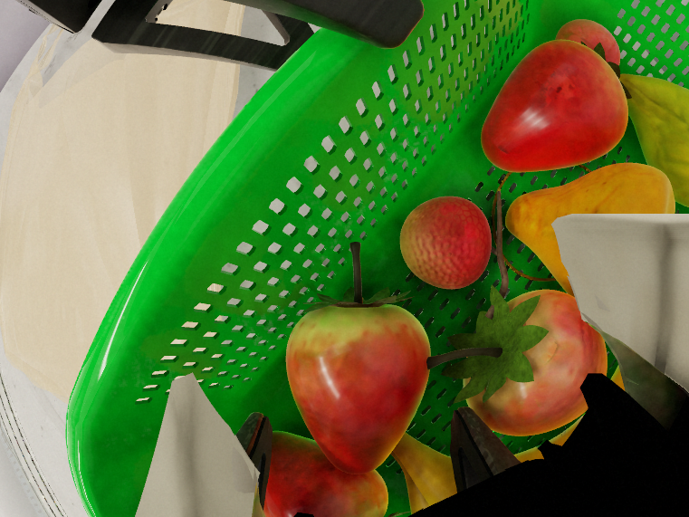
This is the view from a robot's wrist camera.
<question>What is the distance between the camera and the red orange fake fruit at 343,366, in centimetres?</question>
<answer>9.6</answer>
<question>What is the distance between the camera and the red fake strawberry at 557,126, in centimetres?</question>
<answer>10.9</answer>
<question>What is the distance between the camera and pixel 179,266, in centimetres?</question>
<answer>7.2</answer>
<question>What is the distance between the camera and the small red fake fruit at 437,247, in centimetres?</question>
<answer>11.9</answer>
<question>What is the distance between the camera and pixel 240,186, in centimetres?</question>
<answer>7.2</answer>
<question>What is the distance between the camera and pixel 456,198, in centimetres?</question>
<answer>12.5</answer>
